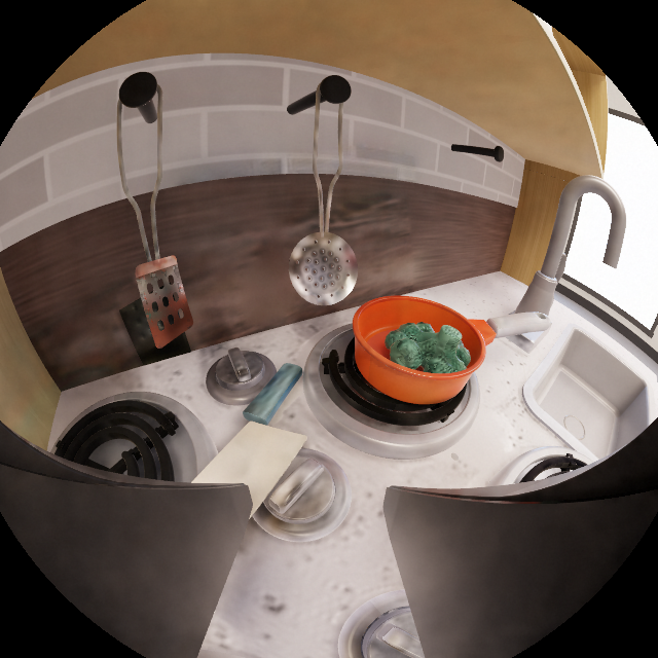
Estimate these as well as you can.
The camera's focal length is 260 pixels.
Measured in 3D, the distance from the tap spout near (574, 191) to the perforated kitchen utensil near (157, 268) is 34.7 cm.
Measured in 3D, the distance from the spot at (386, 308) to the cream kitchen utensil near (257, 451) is 13.6 cm.
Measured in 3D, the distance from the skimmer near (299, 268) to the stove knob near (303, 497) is 12.5 cm.
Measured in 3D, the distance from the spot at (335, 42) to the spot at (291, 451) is 24.3 cm.
